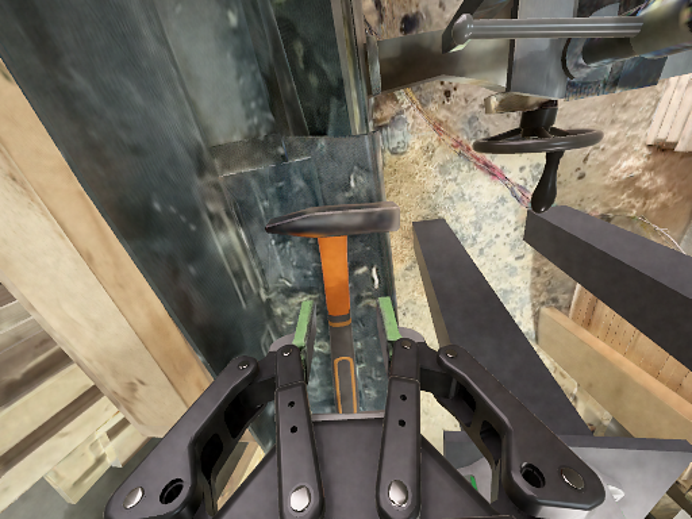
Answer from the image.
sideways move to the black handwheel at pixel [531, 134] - 29cm to the right
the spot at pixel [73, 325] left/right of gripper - left
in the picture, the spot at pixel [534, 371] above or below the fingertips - below
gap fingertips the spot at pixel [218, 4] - 21cm
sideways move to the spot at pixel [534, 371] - 31cm to the right
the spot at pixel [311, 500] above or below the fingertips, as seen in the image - below
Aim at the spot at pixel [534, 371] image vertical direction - down
